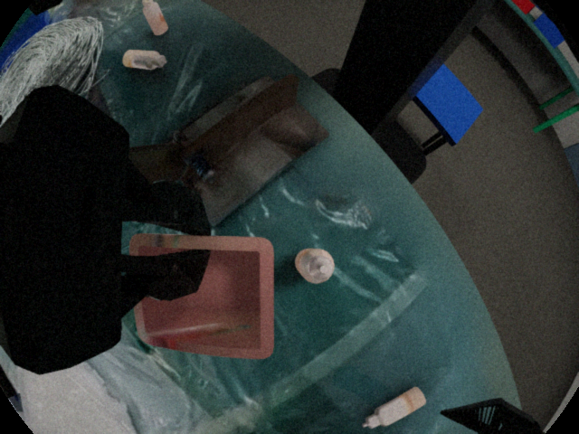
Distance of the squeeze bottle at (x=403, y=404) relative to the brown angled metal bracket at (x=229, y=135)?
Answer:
18.0in
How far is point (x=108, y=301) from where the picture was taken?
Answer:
2.2in
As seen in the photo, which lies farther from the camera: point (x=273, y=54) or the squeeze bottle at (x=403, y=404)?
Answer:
point (x=273, y=54)
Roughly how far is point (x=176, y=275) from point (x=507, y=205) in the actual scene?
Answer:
75.6in
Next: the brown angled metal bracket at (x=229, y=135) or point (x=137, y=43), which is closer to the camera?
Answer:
the brown angled metal bracket at (x=229, y=135)
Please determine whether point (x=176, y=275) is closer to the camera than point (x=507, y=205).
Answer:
yes
